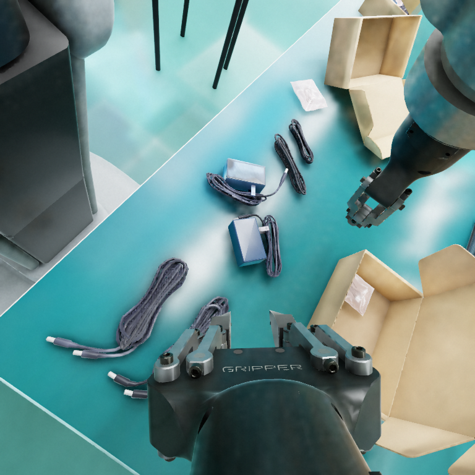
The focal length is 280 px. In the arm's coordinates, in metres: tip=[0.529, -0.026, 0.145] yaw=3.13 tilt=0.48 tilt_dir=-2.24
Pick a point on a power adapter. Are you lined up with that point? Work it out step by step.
Power adapter: at (232, 175)
Spot straight below the gripper: (219, 319)
Offset right in the picture ≈ 0.017 m
Offset up in the picture ≈ 0.183 m
Picture right, in the arm's axes = (cos(yaw), sin(yaw)) = (cos(3.13), sin(3.13)) = (-1.000, 0.012)
Picture up, in the arm's axes = (-sin(yaw), cos(yaw)) = (-0.012, -1.000)
Move = offset right × picture right + offset up × picture up = 0.017 × (-1.000, 0.012) + 0.183 × (-0.012, -1.000) = (-0.019, -0.183) m
New position = tip + move = (0.529, -0.026) + (-0.019, -0.183) = (0.510, -0.209) m
Length of the move = √((-0.019)² + (-0.183)²) = 0.184 m
Lined up (within 0.02 m)? 0.184 ≥ 0.02, so no
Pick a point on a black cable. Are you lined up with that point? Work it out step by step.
Black cable: at (284, 152)
Spot straight below the gripper: (219, 319)
Offset right in the picture ≈ 0.104 m
Offset up in the picture ≈ 0.244 m
Picture right, in the arm's axes = (cos(yaw), sin(yaw)) = (cos(3.13), sin(3.13)) = (-1.000, 0.012)
Picture up, in the arm's axes = (-sin(yaw), cos(yaw)) = (-0.012, -1.000)
Move = offset right × picture right + offset up × picture up = 0.104 × (-1.000, 0.012) + 0.244 × (-0.012, -1.000) = (-0.107, -0.243) m
New position = tip + move = (0.529, -0.026) + (-0.107, -0.243) = (0.422, -0.269) m
Length of the move = √((-0.107)² + (-0.243)²) = 0.266 m
Lined up (within 0.02 m)? 0.266 ≥ 0.02, so no
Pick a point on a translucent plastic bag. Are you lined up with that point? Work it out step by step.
Translucent plastic bag: at (305, 96)
Spot straight below the gripper: (219, 319)
Offset right in the picture ≈ 0.155 m
Offset up in the picture ≈ 0.368 m
Picture right, in the arm's axes = (cos(yaw), sin(yaw)) = (cos(3.13), sin(3.13)) = (-1.000, 0.012)
Picture up, in the arm's axes = (-sin(yaw), cos(yaw)) = (-0.012, -1.000)
Move = offset right × picture right + offset up × picture up = 0.155 × (-1.000, 0.012) + 0.368 × (-0.012, -1.000) = (-0.159, -0.366) m
New position = tip + move = (0.529, -0.026) + (-0.159, -0.366) = (0.370, -0.392) m
Length of the move = √((-0.159)² + (-0.366)²) = 0.399 m
Lined up (within 0.02 m)? 0.399 ≥ 0.02, so no
